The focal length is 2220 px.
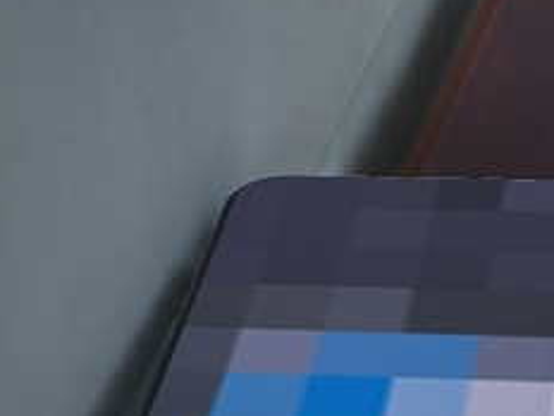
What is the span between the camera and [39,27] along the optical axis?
227mm

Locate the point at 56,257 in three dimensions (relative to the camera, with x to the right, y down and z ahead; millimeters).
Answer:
(-23, 5, 235)

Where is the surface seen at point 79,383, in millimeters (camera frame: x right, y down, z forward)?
(-22, 19, 245)

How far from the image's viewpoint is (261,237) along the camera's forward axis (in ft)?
0.920

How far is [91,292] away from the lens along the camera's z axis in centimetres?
24.7

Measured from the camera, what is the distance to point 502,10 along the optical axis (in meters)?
0.401

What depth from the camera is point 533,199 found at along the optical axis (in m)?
0.284

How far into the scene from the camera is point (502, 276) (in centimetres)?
26.8

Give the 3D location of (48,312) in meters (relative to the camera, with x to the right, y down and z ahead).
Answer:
(-0.024, 0.011, 0.234)

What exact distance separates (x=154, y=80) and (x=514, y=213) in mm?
50

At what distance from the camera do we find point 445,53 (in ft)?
1.486

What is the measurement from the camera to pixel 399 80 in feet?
1.343

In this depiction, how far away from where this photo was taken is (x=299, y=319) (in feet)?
0.859

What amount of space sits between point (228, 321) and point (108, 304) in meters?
0.016

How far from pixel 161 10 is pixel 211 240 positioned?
0.106 ft

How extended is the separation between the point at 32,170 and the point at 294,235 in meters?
0.060
